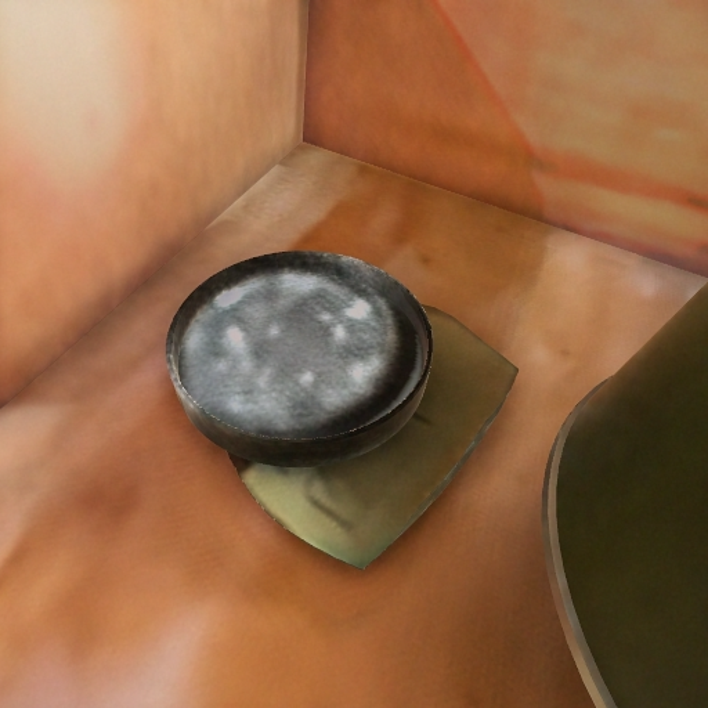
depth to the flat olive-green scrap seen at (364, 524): 142 mm
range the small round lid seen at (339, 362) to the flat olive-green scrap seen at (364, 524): 58 mm
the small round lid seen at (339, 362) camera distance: 176 mm
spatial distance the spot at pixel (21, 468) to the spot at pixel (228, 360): 70 mm
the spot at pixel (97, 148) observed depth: 157 mm
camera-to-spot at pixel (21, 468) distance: 149 mm
